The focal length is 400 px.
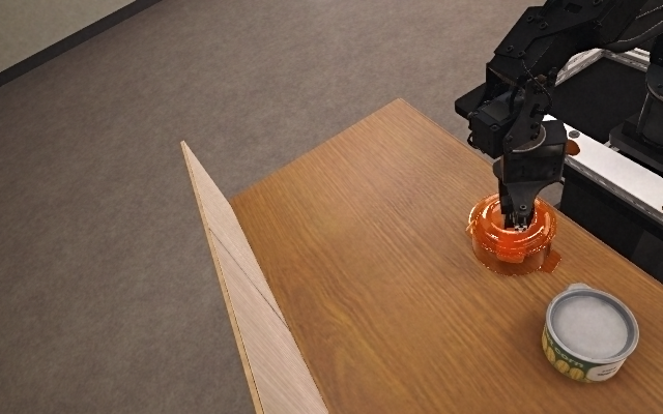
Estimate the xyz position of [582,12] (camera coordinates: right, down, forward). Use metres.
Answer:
(0.160, -0.124, 0.257)

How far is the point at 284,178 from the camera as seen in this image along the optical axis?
66.1 centimetres

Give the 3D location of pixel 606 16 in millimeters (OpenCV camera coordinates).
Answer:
(171, -119, 250)

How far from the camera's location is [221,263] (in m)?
0.352

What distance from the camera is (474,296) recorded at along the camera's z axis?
44.3 cm

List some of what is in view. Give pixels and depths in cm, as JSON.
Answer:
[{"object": "corn can", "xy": [588, 370], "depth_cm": 33.9}]

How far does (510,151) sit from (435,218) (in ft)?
0.700

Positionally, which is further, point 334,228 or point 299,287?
point 334,228

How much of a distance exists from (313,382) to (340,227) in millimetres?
209

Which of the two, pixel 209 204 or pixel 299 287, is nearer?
pixel 209 204

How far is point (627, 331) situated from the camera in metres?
0.335

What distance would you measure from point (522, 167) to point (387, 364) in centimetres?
24.0

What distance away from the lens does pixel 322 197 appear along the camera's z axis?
60.8cm

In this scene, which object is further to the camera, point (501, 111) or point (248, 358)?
point (501, 111)

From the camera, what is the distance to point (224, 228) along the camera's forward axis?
0.473m

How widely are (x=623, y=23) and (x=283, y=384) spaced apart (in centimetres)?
34.4

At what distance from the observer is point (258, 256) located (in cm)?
57.3

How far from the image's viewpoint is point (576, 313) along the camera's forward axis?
356 millimetres
